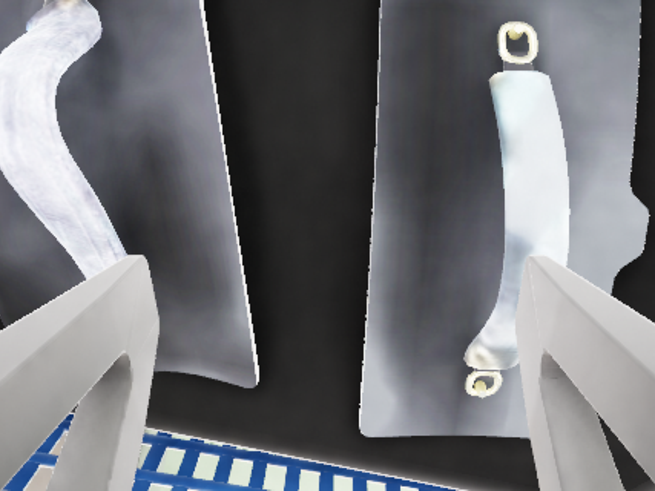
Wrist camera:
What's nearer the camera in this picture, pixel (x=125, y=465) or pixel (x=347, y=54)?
Pixel (x=125, y=465)
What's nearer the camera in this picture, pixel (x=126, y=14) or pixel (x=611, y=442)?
Pixel (x=126, y=14)
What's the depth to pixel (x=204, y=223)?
0.334 metres
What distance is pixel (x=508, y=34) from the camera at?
0.338 metres
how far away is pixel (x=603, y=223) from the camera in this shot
0.348 metres
